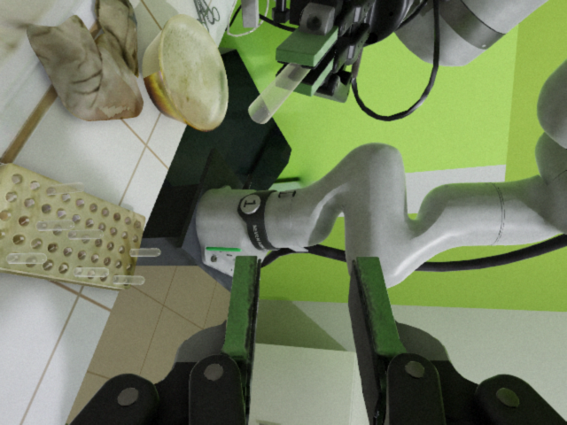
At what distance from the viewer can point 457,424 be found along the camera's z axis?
0.090 meters

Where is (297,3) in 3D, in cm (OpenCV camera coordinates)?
(1.1, -16.4, 31.6)

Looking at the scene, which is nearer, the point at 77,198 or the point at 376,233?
the point at 77,198

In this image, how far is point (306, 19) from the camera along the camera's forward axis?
22.9 cm

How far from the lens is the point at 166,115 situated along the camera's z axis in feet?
2.314

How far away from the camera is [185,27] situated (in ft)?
2.313

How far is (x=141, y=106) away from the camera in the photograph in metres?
0.651

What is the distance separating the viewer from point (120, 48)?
60.7 cm

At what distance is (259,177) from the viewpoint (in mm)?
1435

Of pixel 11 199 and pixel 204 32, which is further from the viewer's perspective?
pixel 204 32

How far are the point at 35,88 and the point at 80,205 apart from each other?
0.152m

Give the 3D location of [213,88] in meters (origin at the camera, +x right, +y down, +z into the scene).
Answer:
(-0.135, -0.240, 0.785)

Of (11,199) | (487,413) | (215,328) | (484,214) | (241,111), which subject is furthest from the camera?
(241,111)

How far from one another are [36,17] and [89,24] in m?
0.066

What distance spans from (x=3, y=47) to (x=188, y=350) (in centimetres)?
56.9

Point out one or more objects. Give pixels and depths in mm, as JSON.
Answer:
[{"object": "cloth towel", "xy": [102, 93], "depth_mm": 559}, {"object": "clear tube", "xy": [283, 83], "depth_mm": 205}, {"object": "cream round container", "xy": [180, 81], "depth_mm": 691}, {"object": "translucent tube", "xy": [57, 190], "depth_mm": 470}]

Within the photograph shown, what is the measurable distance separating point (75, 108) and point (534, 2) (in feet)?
1.744

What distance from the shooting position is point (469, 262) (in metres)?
0.766
